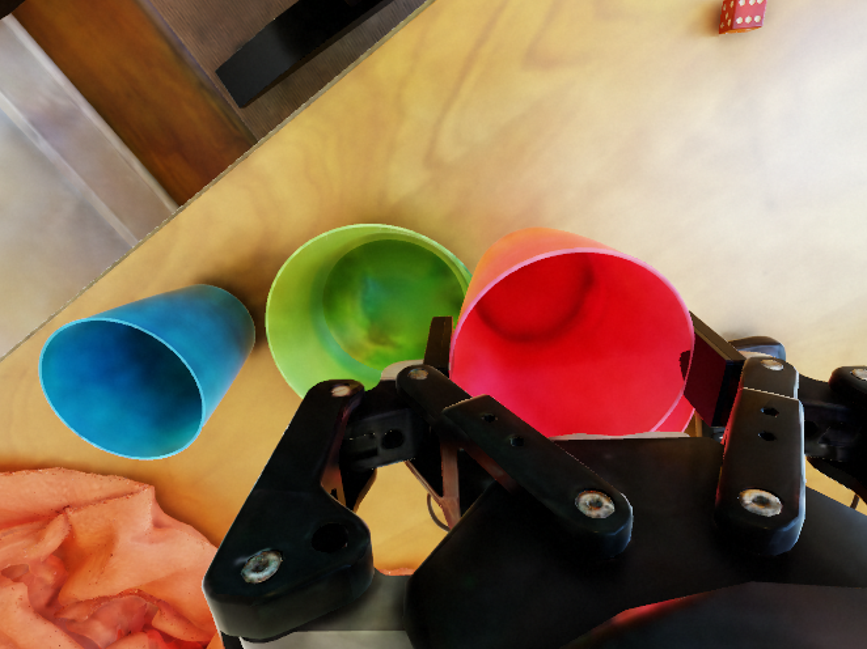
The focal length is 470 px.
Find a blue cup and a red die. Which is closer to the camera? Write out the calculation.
Blue cup: pixel (130, 389), depth ≈ 26.4 cm
Red die: pixel (734, 12), depth ≈ 21.7 cm
Comparison: 21.7 < 26.4
Closer: red die
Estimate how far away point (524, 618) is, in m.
0.063
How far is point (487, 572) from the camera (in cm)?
7.0
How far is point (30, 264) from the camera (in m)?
0.697
